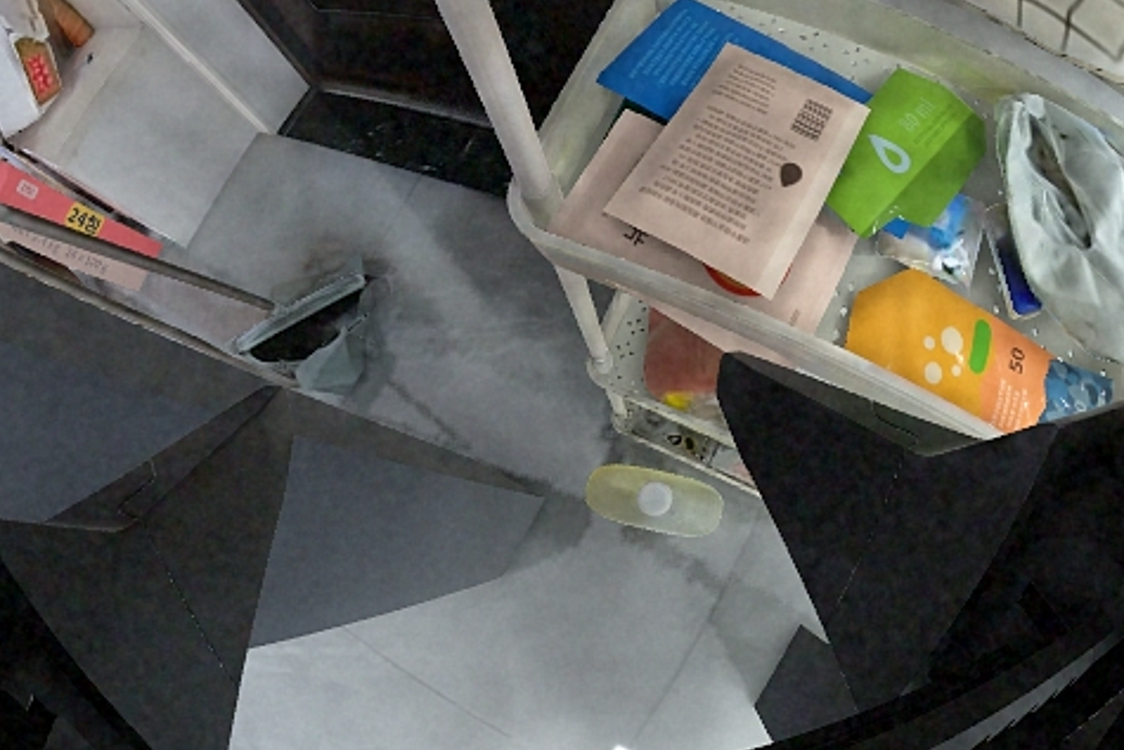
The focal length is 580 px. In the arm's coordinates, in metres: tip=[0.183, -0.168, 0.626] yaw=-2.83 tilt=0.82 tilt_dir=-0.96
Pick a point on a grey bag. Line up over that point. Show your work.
Grey bag: at (1096, 266)
Going straight down, the gripper lands at: (627, 498)
Offset right in the image ≈ 0.282 m
Offset up in the image ≈ 0.047 m
Image right, in the arm's axes = (cos(yaw), sin(yaw)) = (cos(-2.83), sin(-2.83)) = (-0.952, -0.307)
Image up, in the arm's axes = (-sin(yaw), cos(yaw)) = (0.307, -0.952)
Move = offset right × image right + offset up × image up = 0.282 × (-0.952, -0.307) + 0.047 × (0.307, -0.952) = (-0.254, -0.131) m
Goal = tip + move = (0.183, -0.168) + (-0.254, -0.131) = (-0.071, -0.299) m
Distance to move = √((-0.254)² + (-0.131)²) = 0.286 m
Lined up before moving (within 0.02 m)? 0.286 ≥ 0.02, so no
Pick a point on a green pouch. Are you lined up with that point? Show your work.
Green pouch: at (926, 171)
Going straight down, the gripper lands at: (627, 498)
Offset right in the image ≈ 0.196 m
Offset up in the image ≈ 0.114 m
Image right, in the arm's axes = (cos(yaw), sin(yaw)) = (cos(-2.83), sin(-2.83)) = (-0.952, -0.307)
Image up, in the arm's axes = (-sin(yaw), cos(yaw)) = (0.307, -0.952)
Move = offset right × image right + offset up × image up = 0.196 × (-0.952, -0.307) + 0.114 × (0.307, -0.952) = (-0.152, -0.169) m
Goal = tip + move = (0.183, -0.168) + (-0.152, -0.169) = (0.031, -0.337) m
Distance to move = √((-0.152)² + (-0.169)²) = 0.227 m
Lined up (within 0.02 m)? 0.227 ≥ 0.02, so no
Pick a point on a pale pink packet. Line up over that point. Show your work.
Pale pink packet: at (746, 204)
Going straight down, the gripper lands at: (627, 498)
Offset right in the image ≈ 0.087 m
Offset up in the image ≈ 0.098 m
Image right, in the arm's axes = (cos(yaw), sin(yaw)) = (cos(-2.83), sin(-2.83)) = (-0.952, -0.307)
Image up, in the arm's axes = (-sin(yaw), cos(yaw)) = (0.307, -0.952)
Move = offset right × image right + offset up × image up = 0.087 × (-0.952, -0.307) + 0.098 × (0.307, -0.952) = (-0.053, -0.120) m
Goal = tip + move = (0.183, -0.168) + (-0.053, -0.120) = (0.130, -0.288) m
Distance to move = √((-0.053)² + (-0.120)²) = 0.131 m
Lined up before moving (within 0.02 m)? 0.131 ≥ 0.02, so no
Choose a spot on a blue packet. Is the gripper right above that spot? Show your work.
Blue packet: at (682, 65)
Going straight down, the gripper lands at: (627, 498)
Offset right in the image ≈ 0.083 m
Offset up in the image ≈ 0.199 m
Image right, in the arm's axes = (cos(yaw), sin(yaw)) = (cos(-2.83), sin(-2.83)) = (-0.952, -0.307)
Image up, in the arm's axes = (-sin(yaw), cos(yaw)) = (0.307, -0.952)
Move = offset right × image right + offset up × image up = 0.083 × (-0.952, -0.307) + 0.199 × (0.307, -0.952) = (-0.018, -0.215) m
Goal = tip + move = (0.183, -0.168) + (-0.018, -0.215) = (0.165, -0.383) m
Distance to move = √((-0.018)² + (-0.215)²) = 0.216 m
Lined up (within 0.02 m)? 0.216 ≥ 0.02, so no
